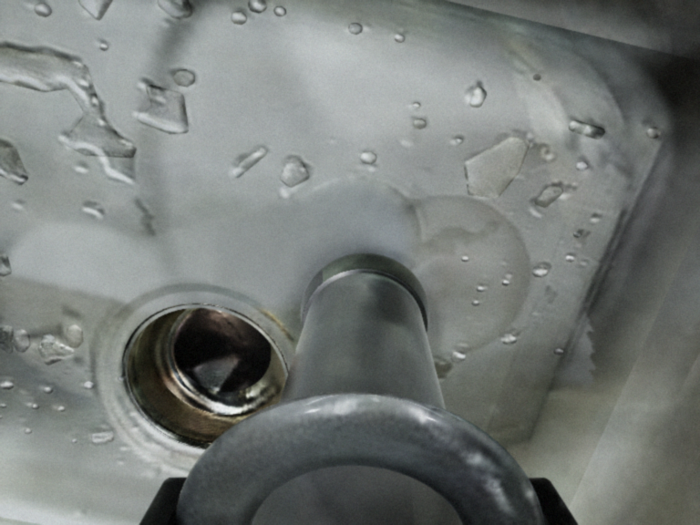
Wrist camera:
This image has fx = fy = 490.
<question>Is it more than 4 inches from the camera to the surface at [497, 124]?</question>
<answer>Yes.</answer>
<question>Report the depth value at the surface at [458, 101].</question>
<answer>Approximately 8.2 inches.</answer>
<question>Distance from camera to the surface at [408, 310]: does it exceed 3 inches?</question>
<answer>Yes.</answer>
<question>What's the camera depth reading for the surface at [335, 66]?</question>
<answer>Looks like 8.1 inches.</answer>
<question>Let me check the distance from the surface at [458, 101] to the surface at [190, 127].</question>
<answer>Estimated: 4.7 inches.</answer>
